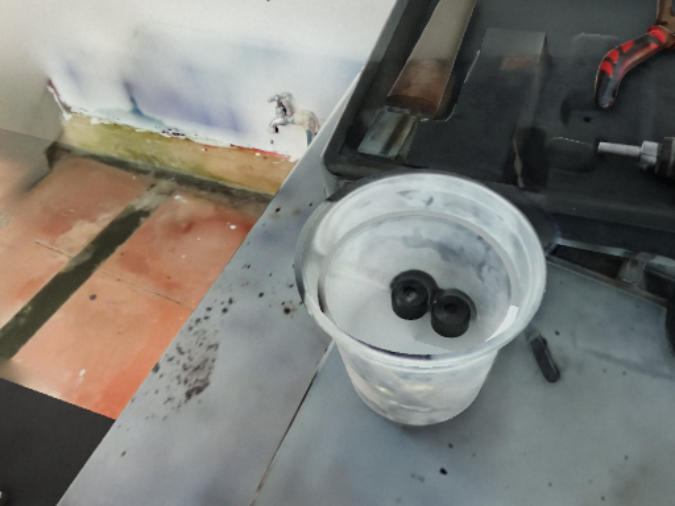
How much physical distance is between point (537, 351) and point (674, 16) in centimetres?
29.6

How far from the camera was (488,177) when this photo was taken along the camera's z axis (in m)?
0.348

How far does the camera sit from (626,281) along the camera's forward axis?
1.226 feet

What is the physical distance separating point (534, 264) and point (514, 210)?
0.033 m

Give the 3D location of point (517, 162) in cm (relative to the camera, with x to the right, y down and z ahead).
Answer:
(11.1, -5.6, 36.3)

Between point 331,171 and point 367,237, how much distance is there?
5.4 cm

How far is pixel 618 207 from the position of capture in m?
0.314

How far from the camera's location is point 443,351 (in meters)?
0.337

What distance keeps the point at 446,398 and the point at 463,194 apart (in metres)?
0.108

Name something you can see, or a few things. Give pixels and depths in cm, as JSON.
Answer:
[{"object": "screwdriver", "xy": [666, 161], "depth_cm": 34.8}, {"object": "black knob", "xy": [450, 324], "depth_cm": 33.4}, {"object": "plastic cup", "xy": [463, 254], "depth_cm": 33.2}]

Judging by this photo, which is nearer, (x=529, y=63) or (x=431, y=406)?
(x=431, y=406)

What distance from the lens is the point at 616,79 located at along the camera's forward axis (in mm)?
408

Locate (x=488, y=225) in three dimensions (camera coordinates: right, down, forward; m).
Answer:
(0.080, -0.014, 0.313)

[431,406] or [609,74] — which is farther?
[609,74]

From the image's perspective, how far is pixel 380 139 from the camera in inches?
14.95

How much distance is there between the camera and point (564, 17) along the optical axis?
1.614ft

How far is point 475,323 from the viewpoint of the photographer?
1.138 feet

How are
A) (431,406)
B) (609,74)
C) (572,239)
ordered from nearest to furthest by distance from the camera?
(431,406), (572,239), (609,74)
